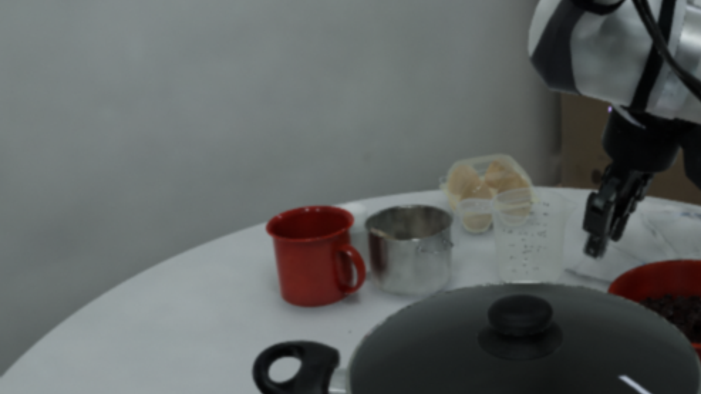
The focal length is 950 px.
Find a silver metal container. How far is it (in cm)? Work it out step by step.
Position in the image: (398, 265)
Edge pixels: (368, 250), (451, 250)
Size in the image = 451 − 368 = 83 px
True size ≈ 8.8 cm
Depth = focal length × true size / size in the image = 950 × 8.8 / 83 = 100.7 cm
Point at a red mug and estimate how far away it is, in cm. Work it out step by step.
Position in the image: (327, 263)
Edge pixels: (276, 264), (354, 247)
Size in the image = √((354 − 276)² + (264 − 247)²) = 80 px
True size ≈ 8.6 cm
Depth = focal length × true size / size in the image = 950 × 8.6 / 80 = 102.1 cm
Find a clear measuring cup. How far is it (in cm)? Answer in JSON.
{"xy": [539, 218], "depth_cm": 95.8}
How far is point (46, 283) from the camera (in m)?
1.202
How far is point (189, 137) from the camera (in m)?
1.290
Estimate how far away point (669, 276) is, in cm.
91.6
